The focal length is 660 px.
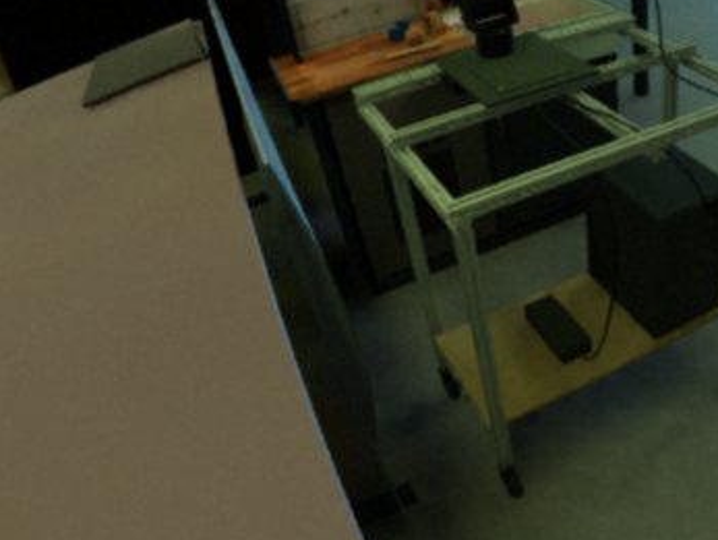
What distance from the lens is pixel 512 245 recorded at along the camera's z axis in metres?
1.606

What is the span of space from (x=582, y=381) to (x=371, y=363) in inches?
20.47

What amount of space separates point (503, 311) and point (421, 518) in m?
0.405

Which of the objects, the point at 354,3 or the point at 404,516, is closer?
the point at 404,516

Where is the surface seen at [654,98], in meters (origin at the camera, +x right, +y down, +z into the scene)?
(0.988, -0.583, 2.021)

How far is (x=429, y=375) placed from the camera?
1.350 metres

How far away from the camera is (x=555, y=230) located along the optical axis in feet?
5.273

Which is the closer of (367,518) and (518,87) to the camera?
(518,87)

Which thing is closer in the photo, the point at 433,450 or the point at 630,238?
the point at 630,238

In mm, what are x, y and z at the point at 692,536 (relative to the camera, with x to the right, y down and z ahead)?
(517, 445, 914)

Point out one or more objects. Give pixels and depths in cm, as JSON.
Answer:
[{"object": "flat grey slab", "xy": [156, 58], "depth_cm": 108.6}]

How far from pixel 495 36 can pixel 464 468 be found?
29.58 inches

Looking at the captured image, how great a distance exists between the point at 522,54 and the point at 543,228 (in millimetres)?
695

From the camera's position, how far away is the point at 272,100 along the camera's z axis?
2.713 m

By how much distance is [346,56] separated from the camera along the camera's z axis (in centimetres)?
137.2

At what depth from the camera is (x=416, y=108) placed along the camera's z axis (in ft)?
4.383

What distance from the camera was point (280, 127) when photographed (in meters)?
2.475

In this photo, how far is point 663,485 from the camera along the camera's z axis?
100.4 cm
